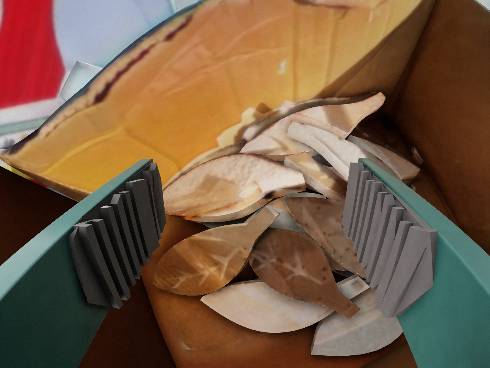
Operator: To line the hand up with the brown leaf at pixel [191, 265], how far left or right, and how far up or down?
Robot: Pointing the fingers straight at the brown leaf at pixel [191, 265] calls for a shift of 4.4 cm left and 8.3 cm down.
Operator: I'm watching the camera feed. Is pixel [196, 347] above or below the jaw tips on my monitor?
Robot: Pixel [196, 347] appears below the jaw tips in the picture.
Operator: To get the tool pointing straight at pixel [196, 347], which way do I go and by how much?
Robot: The horizontal and vertical correction to target pixel [196, 347] is 4.3 cm left and 15.0 cm down.
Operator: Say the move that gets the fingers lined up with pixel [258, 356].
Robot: The in-plane displacement between the gripper axis and pixel [258, 356] amounts to 0.5 cm right and 14.8 cm down.
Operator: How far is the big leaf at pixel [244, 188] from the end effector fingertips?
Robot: The big leaf at pixel [244, 188] lies roughly 8.9 cm from the fingertips.
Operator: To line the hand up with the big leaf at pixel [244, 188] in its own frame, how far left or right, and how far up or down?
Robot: To center the big leaf at pixel [244, 188] on the tool axis, the gripper moves 0.8 cm left and 3.4 cm down.
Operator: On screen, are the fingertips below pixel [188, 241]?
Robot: No.
